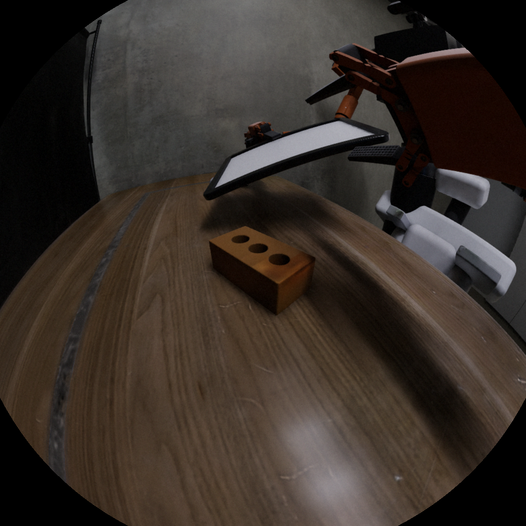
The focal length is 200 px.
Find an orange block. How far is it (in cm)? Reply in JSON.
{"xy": [241, 253], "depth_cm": 18.9}
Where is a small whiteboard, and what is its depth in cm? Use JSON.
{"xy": [270, 155], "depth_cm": 30.0}
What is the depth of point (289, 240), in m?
0.289
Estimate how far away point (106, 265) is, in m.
0.240
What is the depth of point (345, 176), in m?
1.078
